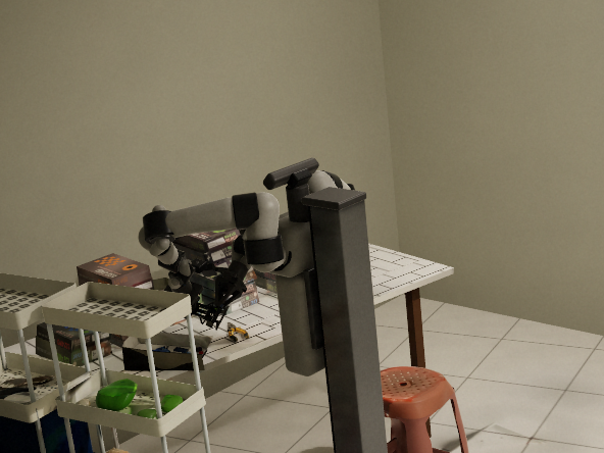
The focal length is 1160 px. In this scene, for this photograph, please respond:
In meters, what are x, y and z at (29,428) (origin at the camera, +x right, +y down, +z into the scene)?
(-0.687, 0.508, 2.924)

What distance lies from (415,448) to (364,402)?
55.5 centimetres

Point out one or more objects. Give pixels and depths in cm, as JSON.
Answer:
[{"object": "rack tray", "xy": [108, 302], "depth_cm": 292.6}, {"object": "white basket rack", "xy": [150, 361], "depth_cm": 269.0}, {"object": "green toy", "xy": [118, 393], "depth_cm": 287.2}, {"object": "red plastic stool", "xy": [419, 397], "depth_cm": 350.1}]

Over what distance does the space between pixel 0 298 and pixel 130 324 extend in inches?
21.05

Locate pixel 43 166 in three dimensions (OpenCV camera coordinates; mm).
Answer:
(-888, -205, 3984)

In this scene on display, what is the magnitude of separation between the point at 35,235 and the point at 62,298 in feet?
3.808

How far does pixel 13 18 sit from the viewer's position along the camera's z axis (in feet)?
12.554

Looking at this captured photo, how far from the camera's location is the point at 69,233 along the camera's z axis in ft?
13.455

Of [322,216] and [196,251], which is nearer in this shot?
[322,216]

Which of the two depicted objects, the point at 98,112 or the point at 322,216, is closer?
the point at 322,216

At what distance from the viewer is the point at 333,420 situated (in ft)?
10.082

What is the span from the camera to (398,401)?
11.471ft

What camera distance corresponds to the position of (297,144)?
16.097 feet

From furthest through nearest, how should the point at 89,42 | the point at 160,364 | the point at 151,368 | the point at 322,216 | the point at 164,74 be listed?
the point at 164,74, the point at 89,42, the point at 160,364, the point at 322,216, the point at 151,368

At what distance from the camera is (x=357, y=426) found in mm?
3013

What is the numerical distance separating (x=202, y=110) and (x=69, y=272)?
0.838m

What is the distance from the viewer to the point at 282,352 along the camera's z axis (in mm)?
5001

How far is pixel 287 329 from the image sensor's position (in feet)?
9.971
